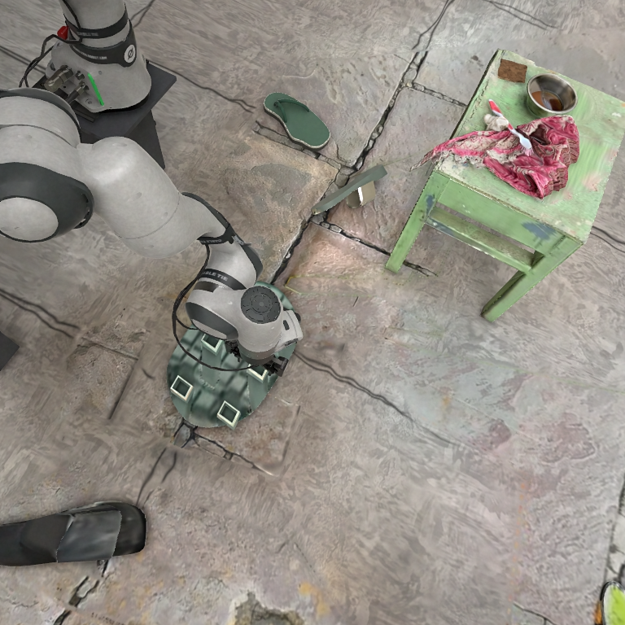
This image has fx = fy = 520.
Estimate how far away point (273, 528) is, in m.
1.143
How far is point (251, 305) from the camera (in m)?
0.883
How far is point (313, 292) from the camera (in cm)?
137.2
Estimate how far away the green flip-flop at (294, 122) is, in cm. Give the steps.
Real size ≈ 10.6 cm
Opposite edges: (285, 132), (309, 108)
Apparent size = √((309 − 285)² + (132 − 108)²) = 34 px
Distance from the camera = focal length × real size ÷ apparent size = 520 × 10.6 ÷ 34 = 162.1 cm
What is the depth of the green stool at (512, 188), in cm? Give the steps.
Real size ≈ 30.9 cm
Opposite edges: (448, 156), (590, 228)
Apparent size = √((590 − 448)² + (228 − 156)²) = 159 px
Distance from the camera = focal length × real size ÷ apparent size = 520 × 30.9 ÷ 159 = 101.1 cm
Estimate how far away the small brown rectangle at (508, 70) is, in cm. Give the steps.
Real size ≈ 6.2 cm
Opposite edges: (498, 67), (525, 75)
Apparent size = √((525 − 498)² + (75 − 67)²) = 28 px
Distance from the camera = focal length × real size ÷ apparent size = 520 × 6.2 ÷ 28 = 115.1 cm
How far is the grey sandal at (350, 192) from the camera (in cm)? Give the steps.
Real size ≈ 7.3 cm
Opposite edges: (345, 185), (359, 207)
Apparent size = √((359 − 345)² + (207 − 185)²) = 26 px
Distance from the camera = focal length × real size ÷ apparent size = 520 × 7.3 ÷ 26 = 146.0 cm
